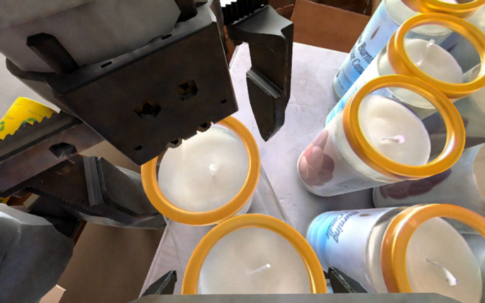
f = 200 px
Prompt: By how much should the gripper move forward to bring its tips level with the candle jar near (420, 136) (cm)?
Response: ~5.3cm.

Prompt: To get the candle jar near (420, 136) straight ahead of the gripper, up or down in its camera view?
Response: Up.

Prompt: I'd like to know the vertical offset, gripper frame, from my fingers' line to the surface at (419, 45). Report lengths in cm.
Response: 13.5cm up.

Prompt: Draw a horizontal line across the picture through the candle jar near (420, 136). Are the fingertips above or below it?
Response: Below.

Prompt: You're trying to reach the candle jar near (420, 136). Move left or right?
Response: Right.

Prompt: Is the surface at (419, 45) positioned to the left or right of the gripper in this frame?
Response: Right.

